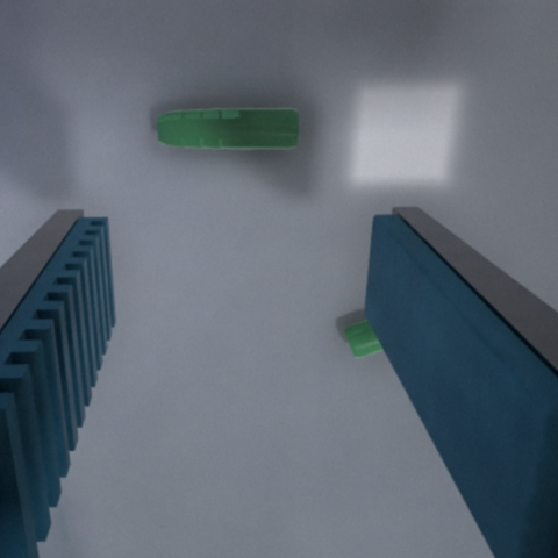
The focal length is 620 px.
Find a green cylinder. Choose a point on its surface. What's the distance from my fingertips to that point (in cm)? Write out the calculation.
Where the fingertips would meet: at (237, 266), depth ≈ 8.9 cm
Green cylinder: at (220, 136), depth ≈ 10.4 cm
Forward = object depth − fingertip depth = 10.4 − 8.9 = 1.5 cm
Right of the fingertips ≈ -0.2 cm
Down from the fingertips ≈ -2.2 cm
Distance = √(forward² + right² + down²) = √(1.5² + (-0.2)² + (-2.2)²) = 2.7 cm
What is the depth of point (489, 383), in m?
0.050
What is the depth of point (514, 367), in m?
0.047
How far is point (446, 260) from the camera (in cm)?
6.7
